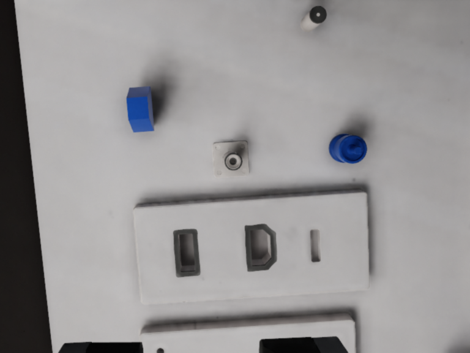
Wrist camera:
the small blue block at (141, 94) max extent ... 2.1 centimeters
